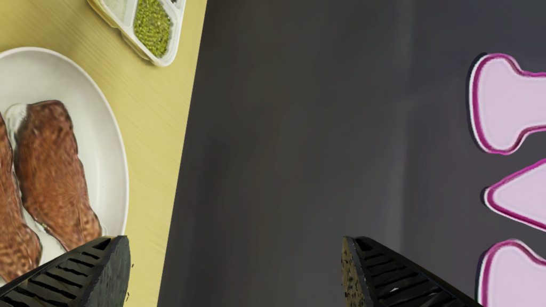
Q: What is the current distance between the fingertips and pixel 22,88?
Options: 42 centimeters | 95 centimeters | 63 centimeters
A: 42 centimeters
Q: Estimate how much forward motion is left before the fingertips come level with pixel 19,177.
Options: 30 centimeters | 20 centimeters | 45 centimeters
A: 30 centimeters
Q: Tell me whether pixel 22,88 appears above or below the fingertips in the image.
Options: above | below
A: above
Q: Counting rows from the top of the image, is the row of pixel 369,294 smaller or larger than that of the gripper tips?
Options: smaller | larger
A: larger
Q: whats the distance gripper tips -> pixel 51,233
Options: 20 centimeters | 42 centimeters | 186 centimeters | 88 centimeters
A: 42 centimeters
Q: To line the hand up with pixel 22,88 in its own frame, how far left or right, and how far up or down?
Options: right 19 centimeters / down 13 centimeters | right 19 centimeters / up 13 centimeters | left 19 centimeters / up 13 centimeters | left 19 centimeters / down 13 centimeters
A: left 19 centimeters / down 13 centimeters
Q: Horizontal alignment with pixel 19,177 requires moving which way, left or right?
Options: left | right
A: left
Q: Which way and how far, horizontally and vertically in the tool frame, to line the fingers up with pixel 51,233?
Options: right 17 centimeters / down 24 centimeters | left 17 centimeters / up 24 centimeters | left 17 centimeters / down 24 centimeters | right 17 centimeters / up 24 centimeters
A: left 17 centimeters / down 24 centimeters
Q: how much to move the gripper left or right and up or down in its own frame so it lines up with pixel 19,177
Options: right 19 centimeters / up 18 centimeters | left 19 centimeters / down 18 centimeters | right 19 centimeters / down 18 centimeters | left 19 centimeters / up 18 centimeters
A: left 19 centimeters / down 18 centimeters
